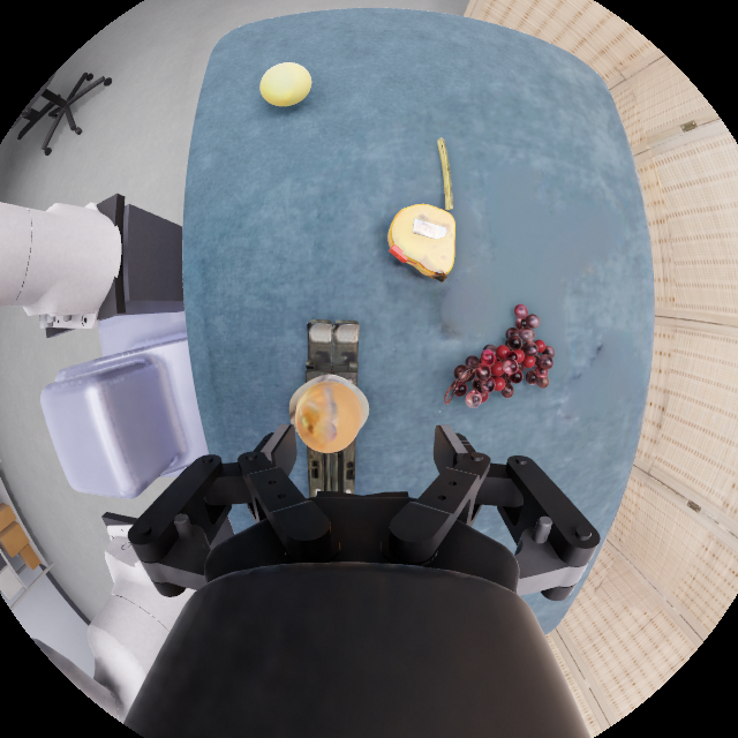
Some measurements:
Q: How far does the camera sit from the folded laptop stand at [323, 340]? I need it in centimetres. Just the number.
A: 31.4
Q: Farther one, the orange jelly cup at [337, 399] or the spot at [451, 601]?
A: orange jelly cup at [337, 399]
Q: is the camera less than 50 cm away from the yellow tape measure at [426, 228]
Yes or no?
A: Yes.
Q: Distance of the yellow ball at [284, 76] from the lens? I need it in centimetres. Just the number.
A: 20.2
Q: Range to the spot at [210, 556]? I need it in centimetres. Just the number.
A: 5.9
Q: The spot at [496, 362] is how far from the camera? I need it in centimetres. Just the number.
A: 30.3
